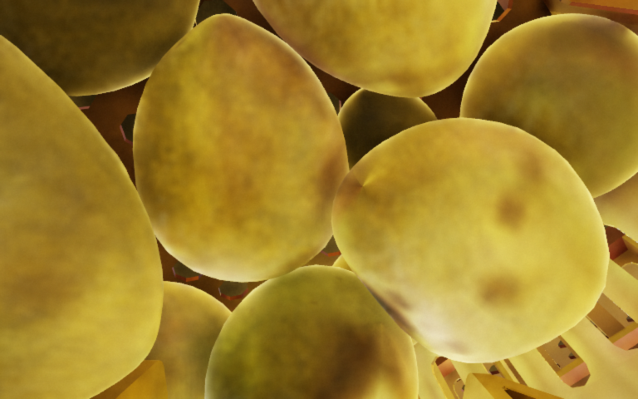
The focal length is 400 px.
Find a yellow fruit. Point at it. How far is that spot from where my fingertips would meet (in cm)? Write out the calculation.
Where the fingertips would meet: pixel (314, 381), depth ≈ 9.1 cm
Yellow fruit: pixel (476, 283), depth ≈ 6.5 cm
Forward = object depth - fingertip depth = 6.5 - 9.1 = -2.6 cm
Right of the fingertips ≈ 2.7 cm
Down from the fingertips ≈ -2.7 cm
Distance = √(forward² + right² + down²) = √((-2.6)² + 2.7² + (-2.7)²) = 4.6 cm
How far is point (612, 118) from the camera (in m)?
0.09
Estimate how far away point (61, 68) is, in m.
0.08
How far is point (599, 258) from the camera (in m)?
0.07
